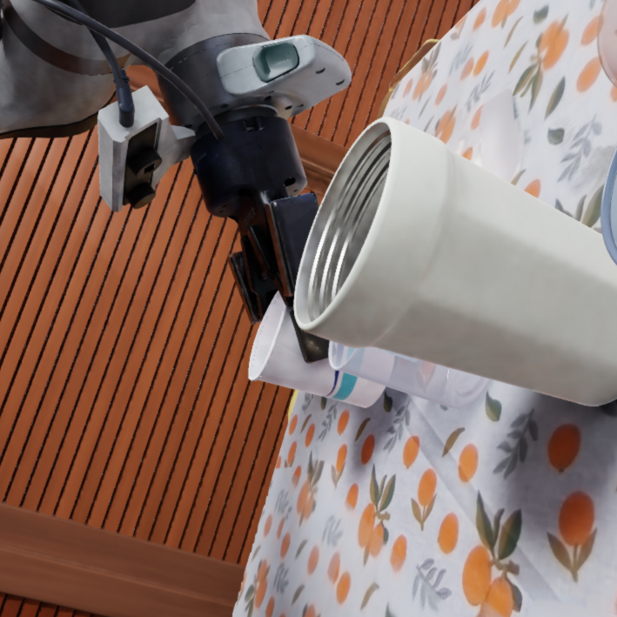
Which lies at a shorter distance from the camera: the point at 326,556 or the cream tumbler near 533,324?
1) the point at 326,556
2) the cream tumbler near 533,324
2)
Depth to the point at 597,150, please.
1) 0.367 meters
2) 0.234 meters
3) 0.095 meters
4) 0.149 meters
1)
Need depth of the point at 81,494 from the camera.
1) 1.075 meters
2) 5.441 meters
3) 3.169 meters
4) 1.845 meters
1)
